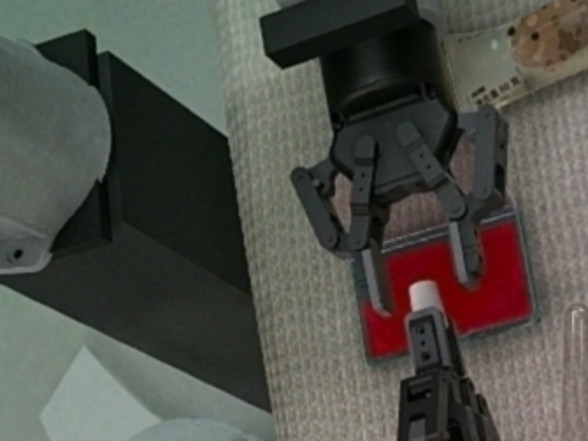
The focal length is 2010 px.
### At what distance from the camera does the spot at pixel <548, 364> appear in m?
1.3

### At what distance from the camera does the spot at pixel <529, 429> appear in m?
1.3

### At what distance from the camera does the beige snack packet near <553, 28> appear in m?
1.3

